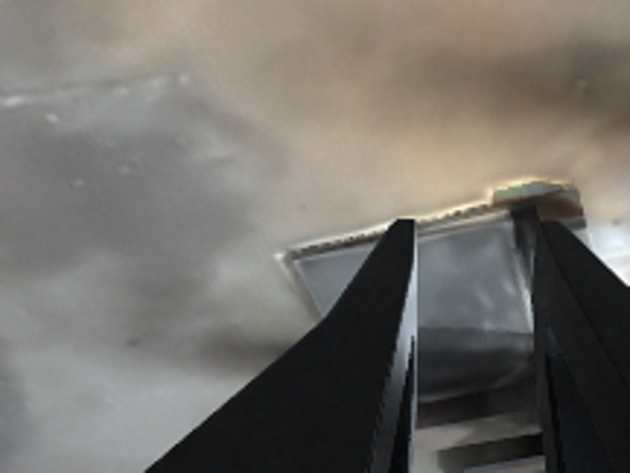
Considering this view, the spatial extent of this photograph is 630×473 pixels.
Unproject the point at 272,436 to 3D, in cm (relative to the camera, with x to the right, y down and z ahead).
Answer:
(-0.3, 1.5, 6.7)

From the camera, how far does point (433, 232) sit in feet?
1.088

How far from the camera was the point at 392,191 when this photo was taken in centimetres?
32.6

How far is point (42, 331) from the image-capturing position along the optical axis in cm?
39.0

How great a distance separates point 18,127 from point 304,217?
0.342 feet

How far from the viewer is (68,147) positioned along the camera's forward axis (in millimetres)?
327

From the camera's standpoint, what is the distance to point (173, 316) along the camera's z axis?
1.242ft

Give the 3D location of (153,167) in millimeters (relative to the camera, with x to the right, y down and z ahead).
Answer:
(-57, -25, 330)

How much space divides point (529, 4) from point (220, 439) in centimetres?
23.7

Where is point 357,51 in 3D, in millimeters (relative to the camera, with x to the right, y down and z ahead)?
(14, -61, 291)

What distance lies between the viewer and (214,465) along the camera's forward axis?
6.4 cm

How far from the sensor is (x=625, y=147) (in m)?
0.304

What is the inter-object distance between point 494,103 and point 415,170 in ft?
0.129

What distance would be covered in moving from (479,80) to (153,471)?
0.815ft

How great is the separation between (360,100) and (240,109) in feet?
0.136

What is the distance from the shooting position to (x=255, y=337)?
38.2 cm

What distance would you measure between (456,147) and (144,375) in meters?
0.179

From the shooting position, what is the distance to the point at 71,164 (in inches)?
13.08
